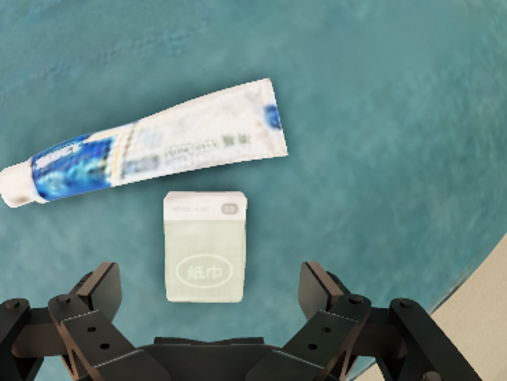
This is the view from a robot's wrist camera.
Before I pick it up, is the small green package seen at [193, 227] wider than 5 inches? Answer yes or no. No.
